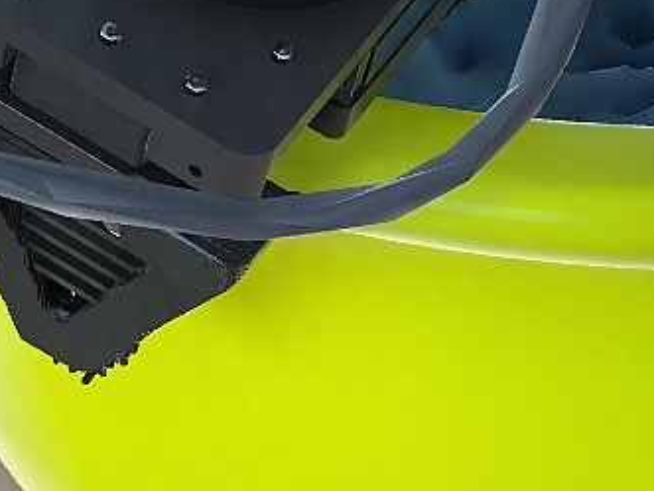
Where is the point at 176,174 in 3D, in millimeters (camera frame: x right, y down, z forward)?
(-24, -11, 1070)

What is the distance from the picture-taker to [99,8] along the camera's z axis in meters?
1.071

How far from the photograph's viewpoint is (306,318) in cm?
117.5

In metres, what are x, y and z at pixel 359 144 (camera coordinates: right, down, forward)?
(0.005, -0.016, 1.108)

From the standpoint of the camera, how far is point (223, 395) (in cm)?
120.6

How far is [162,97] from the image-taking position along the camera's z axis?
3.487ft

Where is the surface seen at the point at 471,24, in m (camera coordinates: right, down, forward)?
(0.028, -0.043, 1.328)

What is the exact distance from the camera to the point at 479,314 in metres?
1.156

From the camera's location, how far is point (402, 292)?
1158 millimetres

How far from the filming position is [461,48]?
1.331m

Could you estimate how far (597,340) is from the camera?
1154 millimetres

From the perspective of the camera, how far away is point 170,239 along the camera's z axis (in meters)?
1.081
